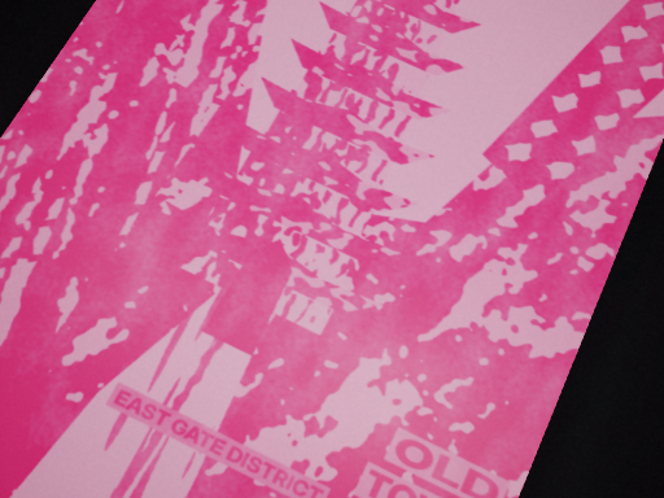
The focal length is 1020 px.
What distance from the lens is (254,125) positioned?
536mm

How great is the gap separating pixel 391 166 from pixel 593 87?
123mm

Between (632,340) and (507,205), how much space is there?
0.092m

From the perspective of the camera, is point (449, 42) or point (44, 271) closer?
point (44, 271)

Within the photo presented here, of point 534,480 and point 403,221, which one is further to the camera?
point 403,221

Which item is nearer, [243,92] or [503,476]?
[503,476]

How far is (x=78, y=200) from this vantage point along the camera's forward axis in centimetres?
51.4

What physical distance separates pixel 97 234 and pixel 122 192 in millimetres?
25

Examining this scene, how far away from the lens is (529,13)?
57.2cm

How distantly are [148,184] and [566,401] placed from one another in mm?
234

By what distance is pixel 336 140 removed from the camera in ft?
1.757

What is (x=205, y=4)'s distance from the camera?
1.841 feet

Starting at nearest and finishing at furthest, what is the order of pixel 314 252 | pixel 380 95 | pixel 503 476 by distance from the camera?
pixel 503 476
pixel 314 252
pixel 380 95

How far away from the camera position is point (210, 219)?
515 mm

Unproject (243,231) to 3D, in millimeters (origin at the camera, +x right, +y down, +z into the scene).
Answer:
(-45, -9, 514)

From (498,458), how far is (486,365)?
45mm

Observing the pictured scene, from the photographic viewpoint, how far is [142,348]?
48.9cm

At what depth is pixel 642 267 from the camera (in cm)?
52.1

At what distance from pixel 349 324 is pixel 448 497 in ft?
0.309

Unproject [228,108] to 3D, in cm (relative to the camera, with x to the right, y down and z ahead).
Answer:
(-5.4, -7.4, 53.9)

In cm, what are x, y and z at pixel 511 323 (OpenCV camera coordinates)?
(8.9, 3.7, 50.5)

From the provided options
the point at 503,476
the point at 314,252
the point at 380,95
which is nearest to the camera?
the point at 503,476

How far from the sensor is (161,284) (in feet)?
1.643
